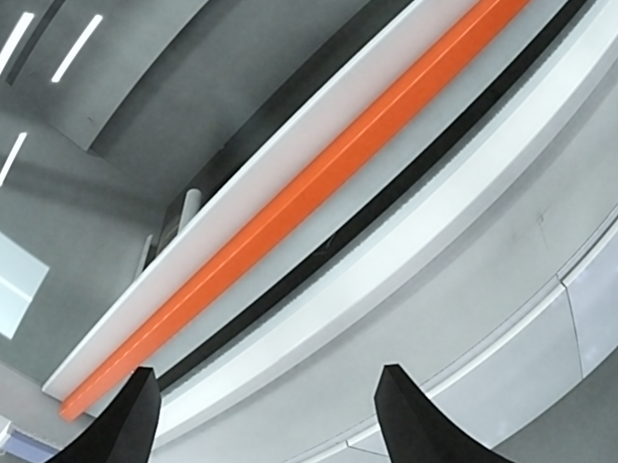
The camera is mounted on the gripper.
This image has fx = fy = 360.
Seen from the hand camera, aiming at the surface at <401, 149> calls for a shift up.
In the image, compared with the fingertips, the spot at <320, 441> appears lower.
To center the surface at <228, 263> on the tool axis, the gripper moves 0.028 m to the left and 0.043 m down.
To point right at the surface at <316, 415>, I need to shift 0.072 m to the right and 0.282 m down.
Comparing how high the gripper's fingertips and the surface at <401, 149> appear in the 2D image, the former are lower.
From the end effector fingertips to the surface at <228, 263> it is 0.174 m.
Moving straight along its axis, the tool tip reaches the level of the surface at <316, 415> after 0.185 m.
